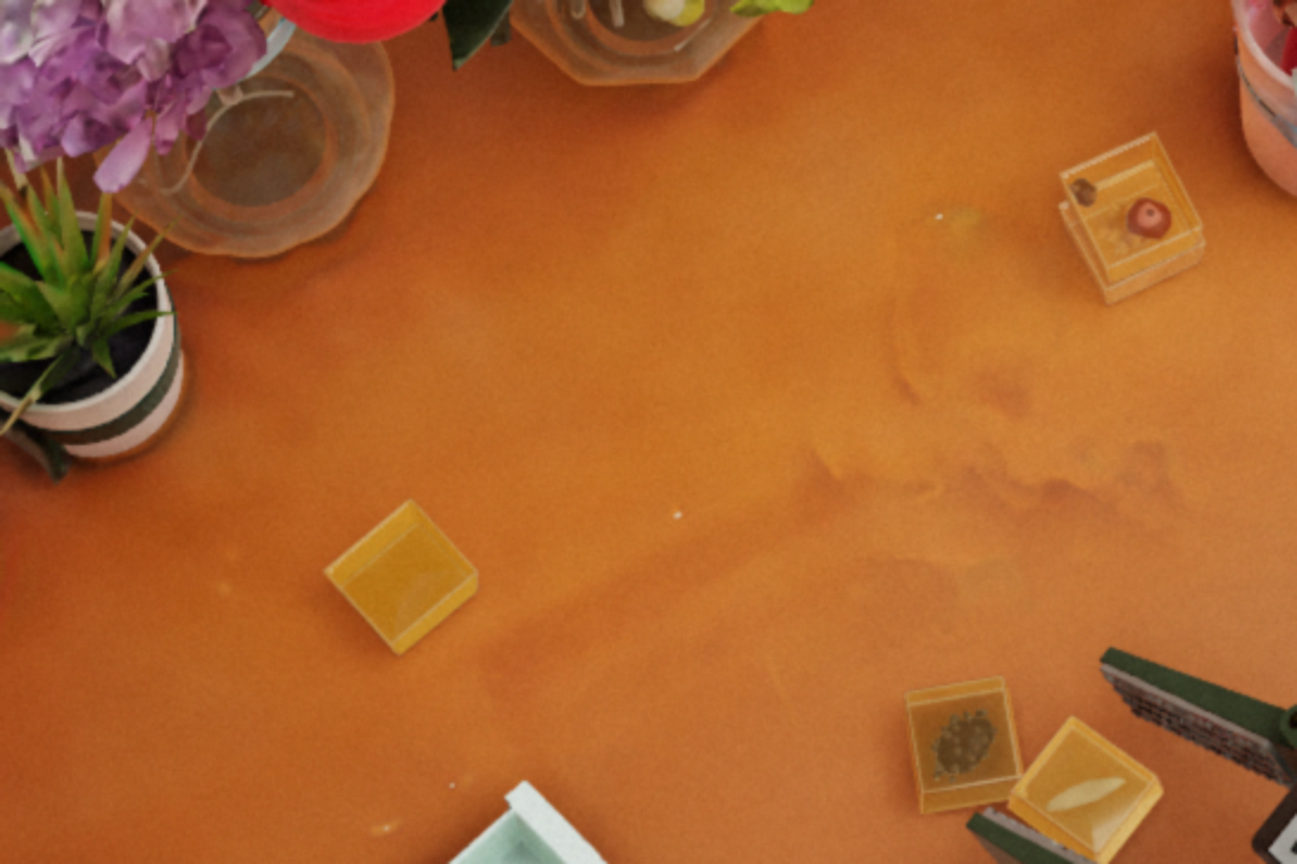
How wide does the plain yellowish block at <393, 572> measure? Answer in centimetres. Just the number. Answer: 3
I'd like the distance from the camera to the white pot at <60, 389>. Answer in centimetres. Just the number. Answer: 142
